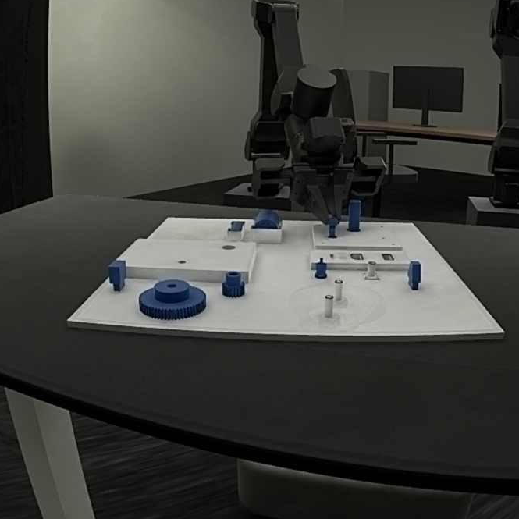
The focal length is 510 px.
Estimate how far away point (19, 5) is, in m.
1.92
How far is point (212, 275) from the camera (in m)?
0.52
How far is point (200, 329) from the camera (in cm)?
41.5
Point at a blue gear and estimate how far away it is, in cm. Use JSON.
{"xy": [152, 303], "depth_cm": 44.0}
